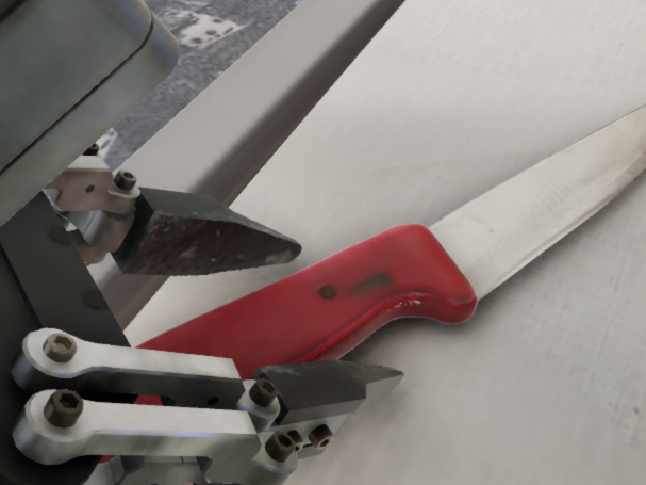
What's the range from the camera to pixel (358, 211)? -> approximately 26.5cm
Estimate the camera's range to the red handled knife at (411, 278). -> approximately 22.8cm
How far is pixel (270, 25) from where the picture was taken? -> approximately 51.2cm
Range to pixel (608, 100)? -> approximately 30.6cm
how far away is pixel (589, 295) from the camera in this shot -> approximately 24.5cm
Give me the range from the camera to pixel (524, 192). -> approximately 26.4cm
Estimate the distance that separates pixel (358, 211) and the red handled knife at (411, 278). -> approximately 4.5cm
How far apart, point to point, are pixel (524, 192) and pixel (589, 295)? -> approximately 4.2cm
